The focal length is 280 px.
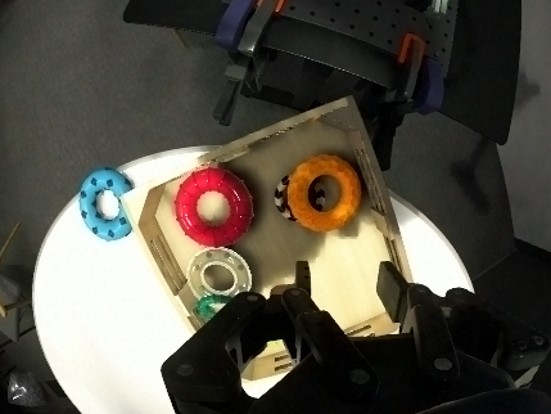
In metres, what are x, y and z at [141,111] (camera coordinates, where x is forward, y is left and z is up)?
(1.338, 0.725, 0.504)

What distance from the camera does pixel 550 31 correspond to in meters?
0.590

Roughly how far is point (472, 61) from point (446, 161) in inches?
50.13

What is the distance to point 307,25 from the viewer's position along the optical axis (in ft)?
0.954

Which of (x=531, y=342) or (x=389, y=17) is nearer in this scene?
(x=531, y=342)

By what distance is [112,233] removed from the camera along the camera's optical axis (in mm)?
325

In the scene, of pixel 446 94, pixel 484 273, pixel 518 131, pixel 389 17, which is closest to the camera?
pixel 389 17

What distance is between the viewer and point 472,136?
133.9 centimetres

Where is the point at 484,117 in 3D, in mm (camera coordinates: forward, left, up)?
(312, -301, 127)

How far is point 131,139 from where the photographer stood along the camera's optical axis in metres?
1.367

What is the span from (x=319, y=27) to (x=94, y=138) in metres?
1.551

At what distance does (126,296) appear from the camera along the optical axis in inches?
14.72

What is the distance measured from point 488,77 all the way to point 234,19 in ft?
1.194

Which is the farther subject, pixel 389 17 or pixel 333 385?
pixel 389 17

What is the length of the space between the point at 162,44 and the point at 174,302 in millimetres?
1459

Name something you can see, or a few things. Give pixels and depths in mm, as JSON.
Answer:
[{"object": "clear ring", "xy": [215, 255], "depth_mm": 330}, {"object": "blue ring", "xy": [103, 226], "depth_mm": 328}, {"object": "teal green ring", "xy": [224, 300], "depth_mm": 323}, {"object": "yellow-orange ring", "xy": [299, 183], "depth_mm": 299}, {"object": "pinkish-red ring", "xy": [190, 228], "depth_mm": 318}]

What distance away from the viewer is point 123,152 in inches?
54.36

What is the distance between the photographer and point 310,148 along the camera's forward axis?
325mm
